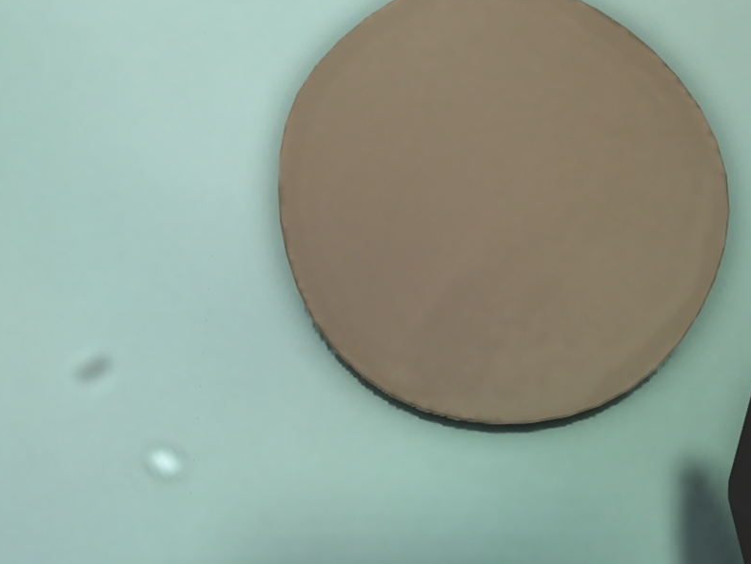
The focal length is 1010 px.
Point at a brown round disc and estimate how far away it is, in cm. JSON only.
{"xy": [550, 163], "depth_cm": 12.3}
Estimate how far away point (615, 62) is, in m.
0.12
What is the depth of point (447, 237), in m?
0.12
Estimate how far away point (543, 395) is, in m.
0.12
